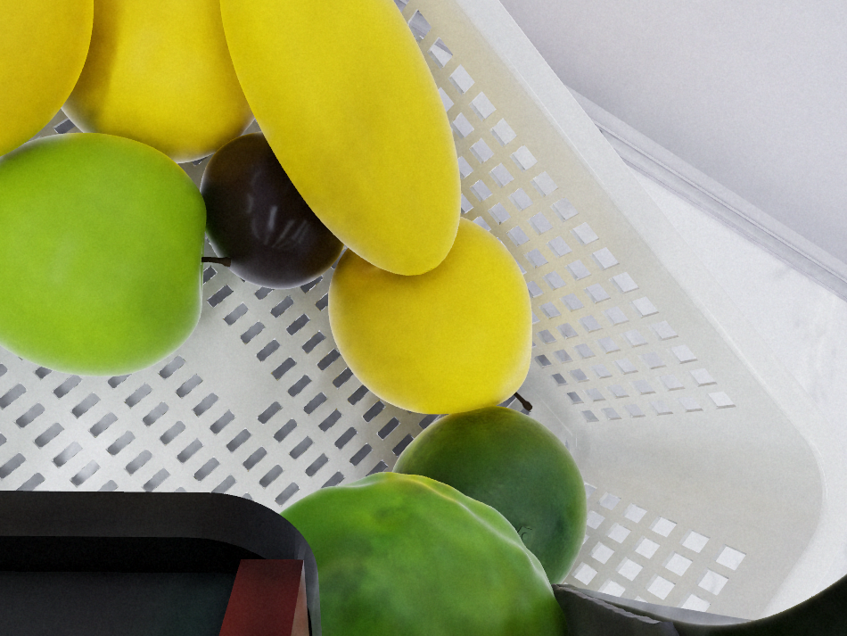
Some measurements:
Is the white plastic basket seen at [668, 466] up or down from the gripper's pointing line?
down
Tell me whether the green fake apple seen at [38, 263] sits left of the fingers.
yes
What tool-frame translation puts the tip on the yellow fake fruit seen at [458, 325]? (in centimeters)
right: 2.4 centimetres, then up: 2.4 centimetres, then forward: 8.0 centimetres
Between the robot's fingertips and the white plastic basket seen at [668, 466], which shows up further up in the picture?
the white plastic basket seen at [668, 466]
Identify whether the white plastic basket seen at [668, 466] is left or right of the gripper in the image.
right
